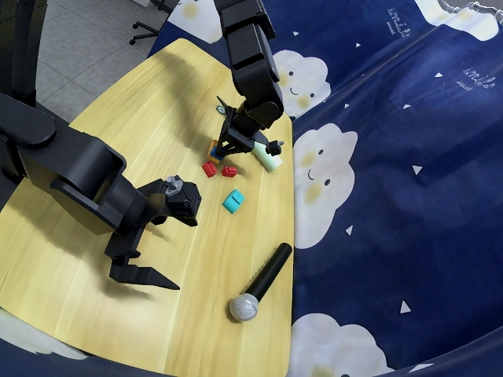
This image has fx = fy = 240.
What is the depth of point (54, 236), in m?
0.259
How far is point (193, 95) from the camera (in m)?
0.641
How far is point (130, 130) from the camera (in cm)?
44.0
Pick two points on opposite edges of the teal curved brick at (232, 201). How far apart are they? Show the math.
True span ~ 5.0 cm
Edge pixels: (227, 209), (240, 192)
Span in pixels = sqrt((240 - 227)**2 + (209 - 192)**2) = 21 px
